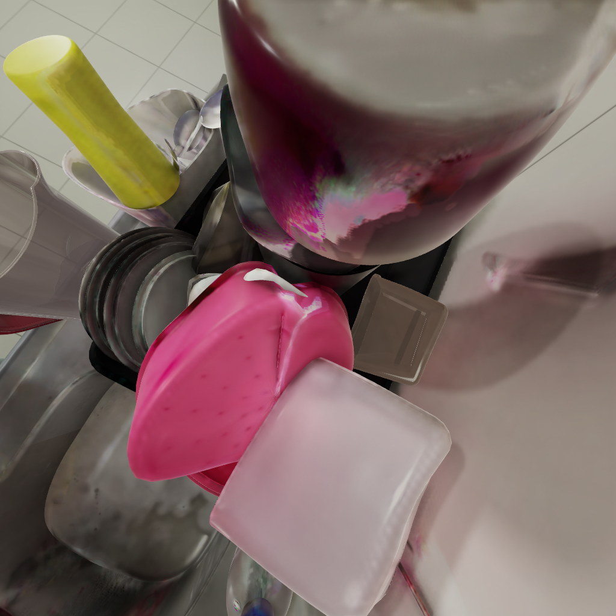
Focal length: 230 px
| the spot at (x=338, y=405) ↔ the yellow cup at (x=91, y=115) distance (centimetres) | 33 |
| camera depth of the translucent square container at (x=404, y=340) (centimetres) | 25 |
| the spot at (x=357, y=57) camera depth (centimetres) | 8 |
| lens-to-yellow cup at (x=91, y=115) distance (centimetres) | 20 |
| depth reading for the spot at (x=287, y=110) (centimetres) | 8 |
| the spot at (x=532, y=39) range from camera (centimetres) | 7 |
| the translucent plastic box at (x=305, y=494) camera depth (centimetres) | 16 |
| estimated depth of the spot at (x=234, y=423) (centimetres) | 17 |
